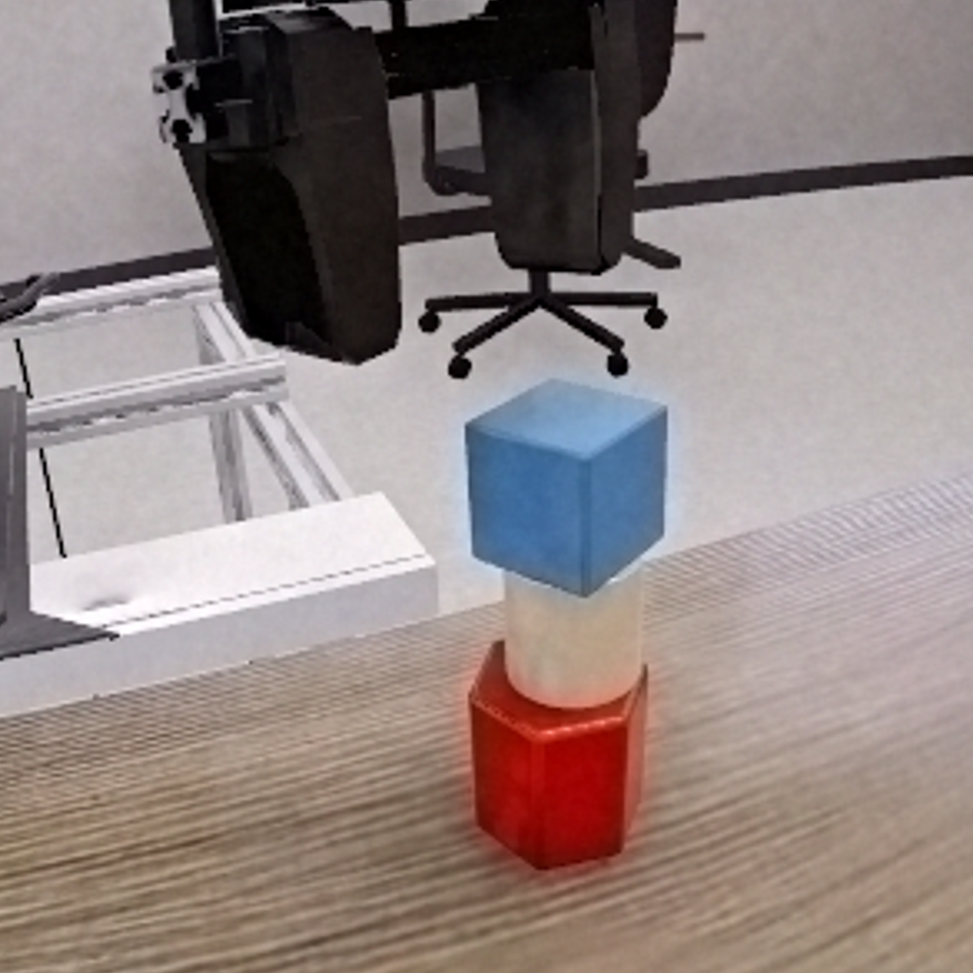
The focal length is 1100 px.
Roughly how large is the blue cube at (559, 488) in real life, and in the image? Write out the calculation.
Real size ≈ 3.9 cm
Edges: (469, 488), (667, 488)
Size in the image = 667 − 469 = 198 px
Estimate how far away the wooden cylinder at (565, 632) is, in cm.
22.0
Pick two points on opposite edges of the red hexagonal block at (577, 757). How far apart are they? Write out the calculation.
Real size ≈ 3.8 cm
Edges: (472, 751), (643, 761)
Size in the image = √((643 − 472)² + (761 − 751)²) = 171 px
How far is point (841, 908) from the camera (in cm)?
20.7
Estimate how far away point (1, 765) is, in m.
0.27
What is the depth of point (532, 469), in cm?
19.8
